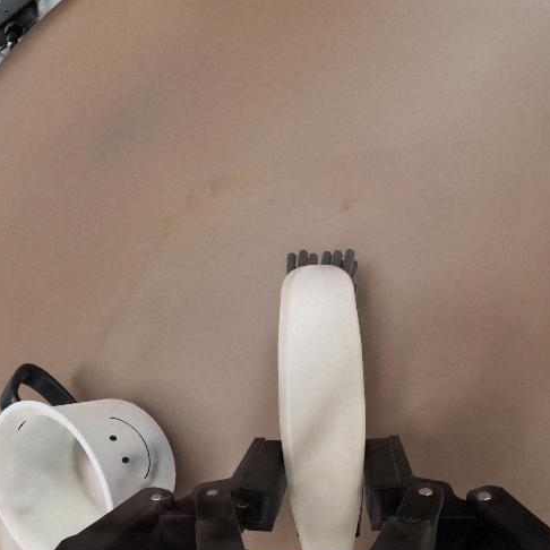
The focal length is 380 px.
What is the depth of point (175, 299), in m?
0.233
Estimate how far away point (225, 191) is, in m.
0.238
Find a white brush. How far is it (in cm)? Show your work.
Position in the image: (310, 367)
Opposite edges: (278, 404), (365, 404)
Size in pixels = 365 - 278 = 87 px
Actual size ≈ 3.5 cm
Distance = focal length * actual size / size in pixels = 380 * 3.5 / 87 = 15.3 cm
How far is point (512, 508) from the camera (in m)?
0.092
